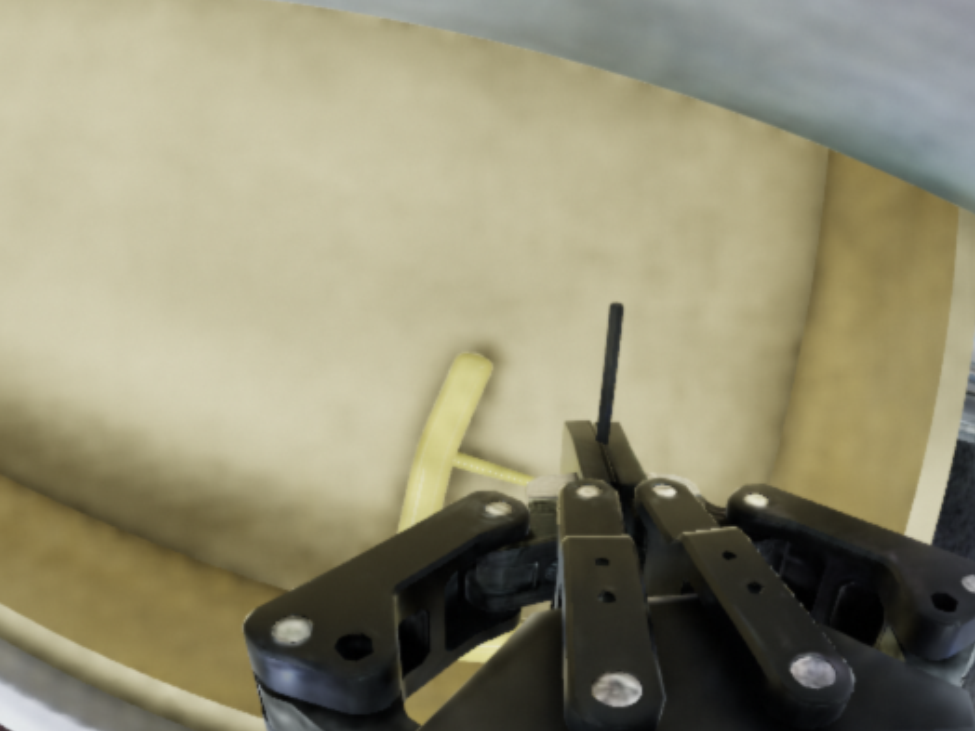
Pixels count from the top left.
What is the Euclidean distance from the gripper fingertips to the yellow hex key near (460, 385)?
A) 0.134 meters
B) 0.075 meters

B)

